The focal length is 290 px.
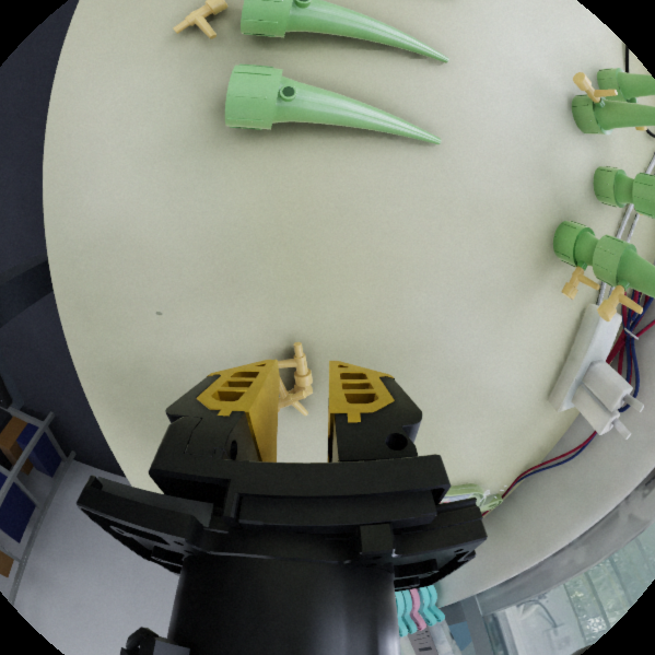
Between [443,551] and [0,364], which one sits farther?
[0,364]

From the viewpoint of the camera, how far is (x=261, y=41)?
0.088 metres

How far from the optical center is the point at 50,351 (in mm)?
944

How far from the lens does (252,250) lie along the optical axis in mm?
143

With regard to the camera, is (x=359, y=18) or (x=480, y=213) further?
(x=480, y=213)

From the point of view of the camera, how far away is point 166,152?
0.365 ft

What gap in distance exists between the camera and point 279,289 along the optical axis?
0.154 m

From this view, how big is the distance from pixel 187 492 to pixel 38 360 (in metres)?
1.743

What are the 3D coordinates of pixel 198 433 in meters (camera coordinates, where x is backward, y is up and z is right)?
(-0.063, -0.026, -0.032)

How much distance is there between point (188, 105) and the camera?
10.1 centimetres

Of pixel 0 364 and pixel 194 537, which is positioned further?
pixel 0 364

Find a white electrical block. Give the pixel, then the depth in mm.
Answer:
(596, 331), 170 mm

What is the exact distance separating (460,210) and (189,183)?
0.480 ft

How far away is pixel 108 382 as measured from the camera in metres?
0.175

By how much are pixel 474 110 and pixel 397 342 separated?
0.149 metres

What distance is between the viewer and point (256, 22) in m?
0.069

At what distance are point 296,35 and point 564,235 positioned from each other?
0.198 m

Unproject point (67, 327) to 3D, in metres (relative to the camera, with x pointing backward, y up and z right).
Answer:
(-0.149, 0.000, -0.191)
